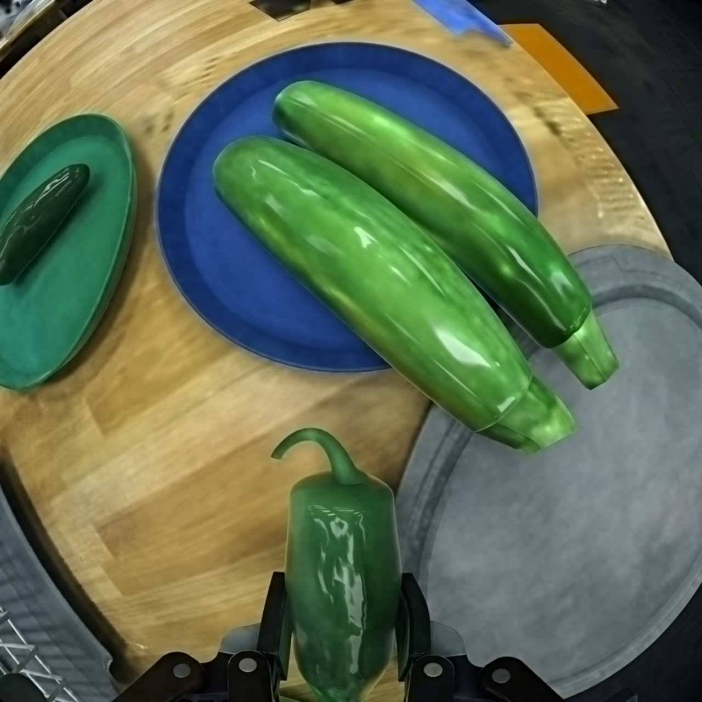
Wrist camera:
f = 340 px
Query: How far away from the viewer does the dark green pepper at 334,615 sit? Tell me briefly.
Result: Roughly 8.4 centimeters from the viewpoint.
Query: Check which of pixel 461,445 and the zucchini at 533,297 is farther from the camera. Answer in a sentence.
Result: The more distant is pixel 461,445.
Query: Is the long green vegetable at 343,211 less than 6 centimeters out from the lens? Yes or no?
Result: no
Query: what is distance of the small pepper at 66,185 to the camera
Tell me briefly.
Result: Estimated at 13.0 centimeters.
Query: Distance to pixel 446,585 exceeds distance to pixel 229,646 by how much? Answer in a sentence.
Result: It's 7.6 centimeters deeper.
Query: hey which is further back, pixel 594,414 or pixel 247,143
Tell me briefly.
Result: pixel 594,414
